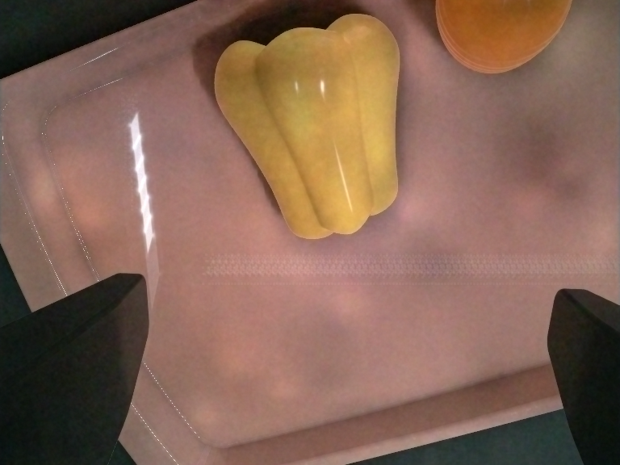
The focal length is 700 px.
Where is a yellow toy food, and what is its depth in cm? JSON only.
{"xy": [345, 110], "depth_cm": 17.1}
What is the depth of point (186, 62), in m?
0.189
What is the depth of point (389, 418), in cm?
23.0
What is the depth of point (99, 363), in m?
0.089
